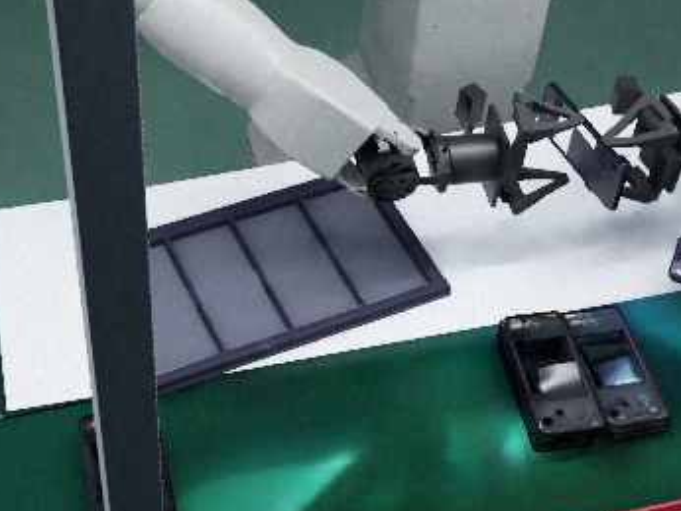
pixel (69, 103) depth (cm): 70
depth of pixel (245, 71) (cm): 147
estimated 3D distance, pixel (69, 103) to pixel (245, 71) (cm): 78
